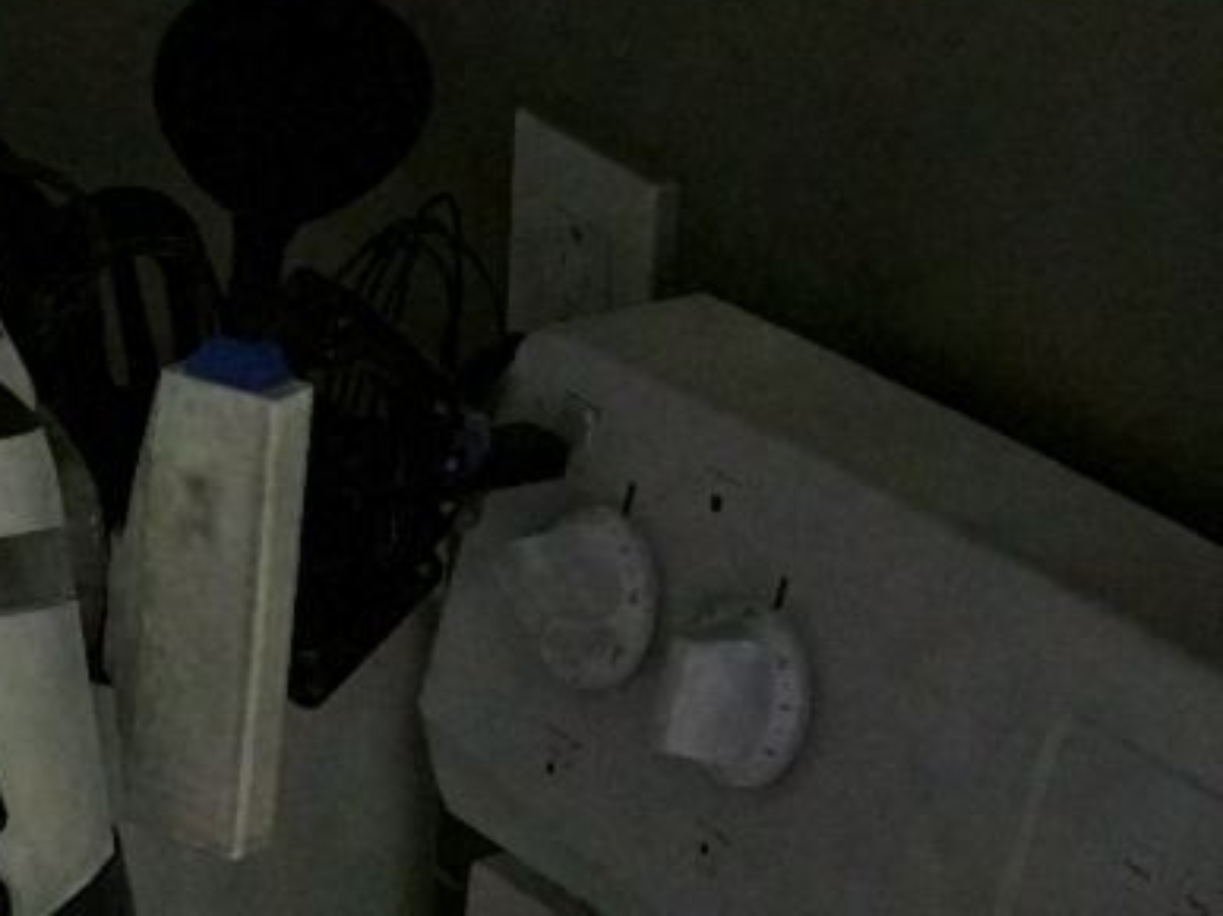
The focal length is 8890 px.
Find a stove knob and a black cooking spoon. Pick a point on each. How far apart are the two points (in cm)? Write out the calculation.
Stove knob: at (731, 683), depth ≈ 247.0 cm
Black cooking spoon: at (289, 52), depth ≈ 270.6 cm
Gap in the image plane ≈ 21.4 cm
Depth gap = 270.6 − 247.0 = 23.6 cm
Straight-line distance = √(gap in the image plane² + depth gap²) = √(21.4² + 23.6²) = 31.9 cm
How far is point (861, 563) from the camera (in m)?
2.45
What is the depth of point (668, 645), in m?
2.52
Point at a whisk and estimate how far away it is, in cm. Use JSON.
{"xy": [453, 342], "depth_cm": 263.6}
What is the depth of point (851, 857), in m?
2.45
